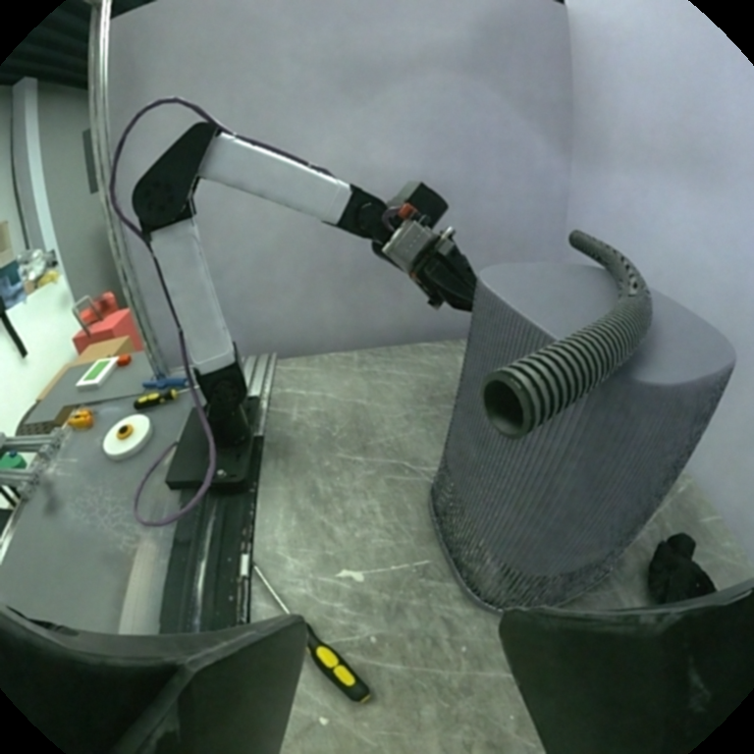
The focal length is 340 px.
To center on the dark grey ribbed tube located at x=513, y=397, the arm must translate right.
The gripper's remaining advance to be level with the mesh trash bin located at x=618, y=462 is 0.083m.
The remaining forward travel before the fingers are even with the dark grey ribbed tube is 0.057m.
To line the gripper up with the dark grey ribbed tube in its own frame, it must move 0.048m up.
